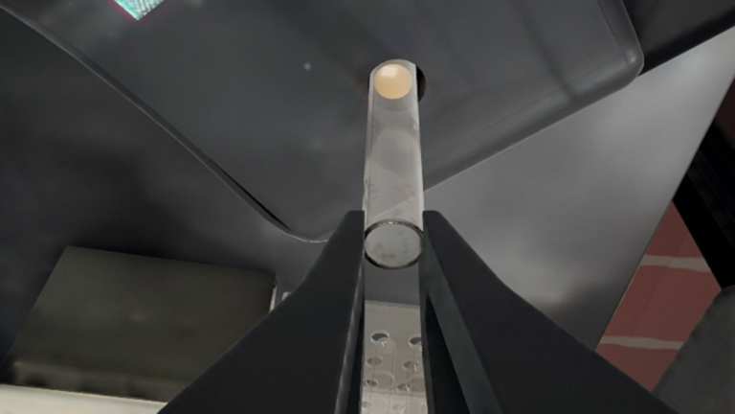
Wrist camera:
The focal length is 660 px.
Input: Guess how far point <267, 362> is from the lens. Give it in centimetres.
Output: ~6.6cm
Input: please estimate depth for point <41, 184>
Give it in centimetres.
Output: ~27.8cm
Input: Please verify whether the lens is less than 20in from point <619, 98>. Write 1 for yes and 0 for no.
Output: 1
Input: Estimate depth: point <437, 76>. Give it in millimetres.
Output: ~161mm
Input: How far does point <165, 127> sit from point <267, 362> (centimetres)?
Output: ~11.9cm
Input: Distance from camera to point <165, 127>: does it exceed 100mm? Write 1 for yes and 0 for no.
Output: 1
